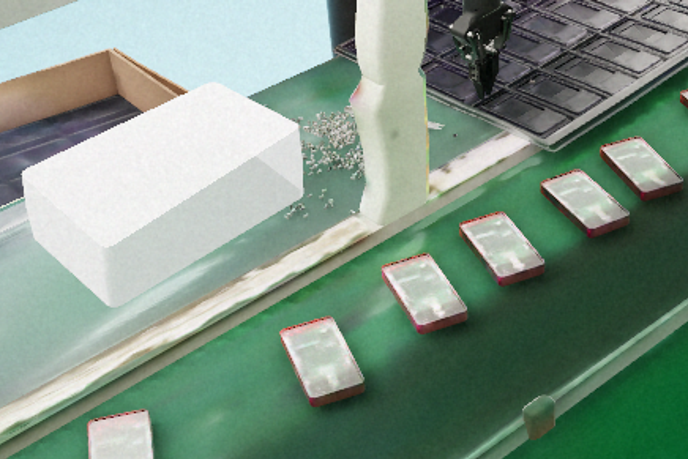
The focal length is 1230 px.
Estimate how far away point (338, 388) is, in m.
1.269
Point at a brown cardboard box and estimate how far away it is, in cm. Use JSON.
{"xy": [44, 100], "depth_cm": 213.0}
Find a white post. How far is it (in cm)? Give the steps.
Pixel: (395, 185)
Edges: (353, 112), (427, 112)
Size in the image = 427 - 353 = 74 px
Actual size ≈ 8.6 cm
Depth = focal length × actual size / size in the image = 1230 × 8.6 / 74 = 142.9 cm
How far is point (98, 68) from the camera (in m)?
2.160
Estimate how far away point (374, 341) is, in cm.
134.6
